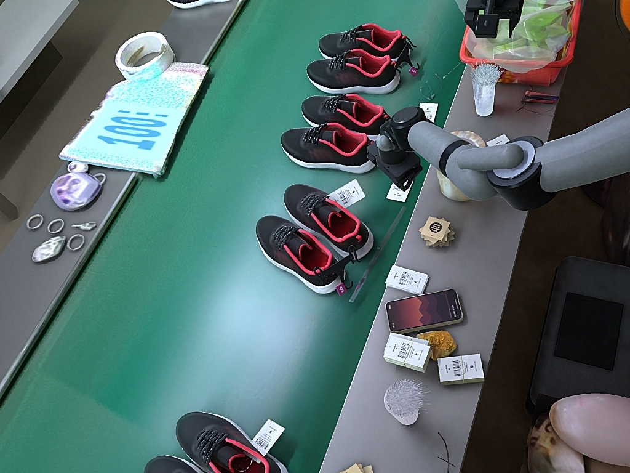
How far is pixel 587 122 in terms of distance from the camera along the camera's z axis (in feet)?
7.428

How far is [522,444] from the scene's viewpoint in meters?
1.742

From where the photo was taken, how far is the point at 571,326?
1.677 metres

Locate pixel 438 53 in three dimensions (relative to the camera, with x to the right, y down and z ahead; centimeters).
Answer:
(33.6, -49.6, 164.4)

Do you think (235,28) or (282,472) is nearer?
(282,472)

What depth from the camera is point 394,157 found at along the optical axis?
3.957 ft

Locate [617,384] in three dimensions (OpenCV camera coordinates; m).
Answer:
(0.789, 0.386, 1.577)

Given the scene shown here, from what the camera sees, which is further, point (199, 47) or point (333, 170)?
point (199, 47)

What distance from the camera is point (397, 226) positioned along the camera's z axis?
139.0 cm

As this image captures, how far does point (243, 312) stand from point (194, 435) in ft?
0.972

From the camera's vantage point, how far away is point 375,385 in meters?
1.188

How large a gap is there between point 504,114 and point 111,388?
111.6 cm

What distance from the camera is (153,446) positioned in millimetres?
1256

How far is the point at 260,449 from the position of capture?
1154 mm

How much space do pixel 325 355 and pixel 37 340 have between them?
0.715 meters

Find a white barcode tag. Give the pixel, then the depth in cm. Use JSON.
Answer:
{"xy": [408, 276], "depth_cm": 128.5}

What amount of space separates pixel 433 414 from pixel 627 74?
71.86 inches

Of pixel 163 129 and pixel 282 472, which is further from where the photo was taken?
pixel 163 129
